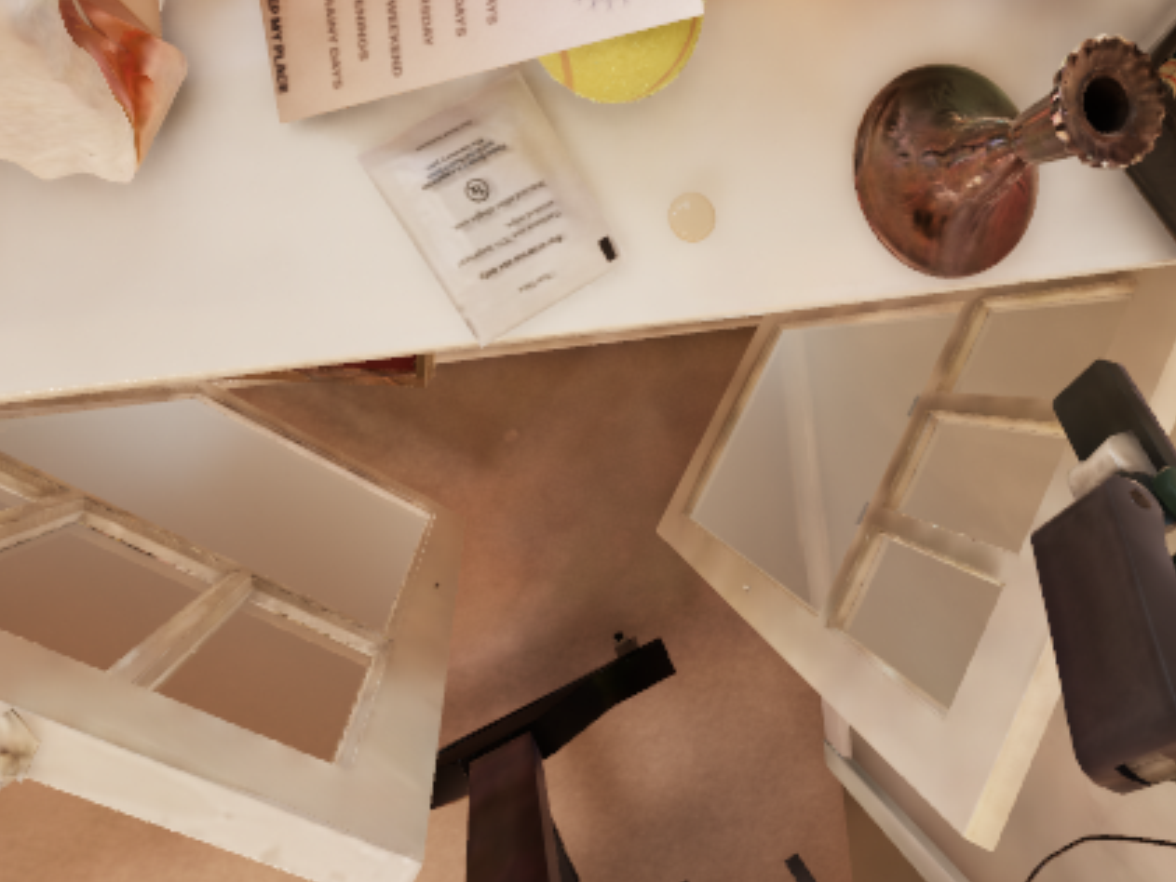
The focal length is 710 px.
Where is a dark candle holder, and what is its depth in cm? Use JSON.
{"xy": [973, 185], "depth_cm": 29.2}
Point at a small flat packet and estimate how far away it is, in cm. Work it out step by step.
Pixel: (495, 207)
Edge pixels: (436, 112), (551, 306)
Apparent span = √((551 − 436)² + (306 − 112)²) = 226 px
Physical span ≈ 8.1 cm
Distance = focal length × physical span / apparent span = 710 × 8.1 / 226 = 25.4 cm
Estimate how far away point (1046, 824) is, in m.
0.893
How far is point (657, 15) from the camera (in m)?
0.209
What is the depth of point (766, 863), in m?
1.477
